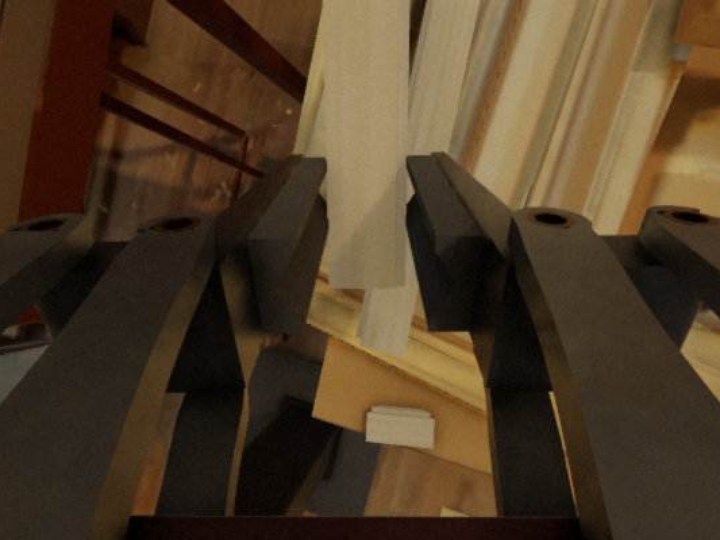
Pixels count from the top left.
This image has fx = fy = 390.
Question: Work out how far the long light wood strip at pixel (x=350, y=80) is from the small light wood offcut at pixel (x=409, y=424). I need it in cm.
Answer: Best guess: 23.5 centimetres.

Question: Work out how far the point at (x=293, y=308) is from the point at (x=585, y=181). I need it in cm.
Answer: Best guess: 17.6 centimetres.

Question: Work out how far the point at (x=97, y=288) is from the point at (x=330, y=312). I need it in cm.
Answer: Best guess: 22.9 centimetres.

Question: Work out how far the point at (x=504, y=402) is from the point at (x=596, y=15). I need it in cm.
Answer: Best guess: 21.7 centimetres.

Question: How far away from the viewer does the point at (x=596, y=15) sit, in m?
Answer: Roughly 0.188 metres from the viewpoint.

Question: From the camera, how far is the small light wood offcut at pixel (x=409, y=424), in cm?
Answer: About 27.3 centimetres from the camera.

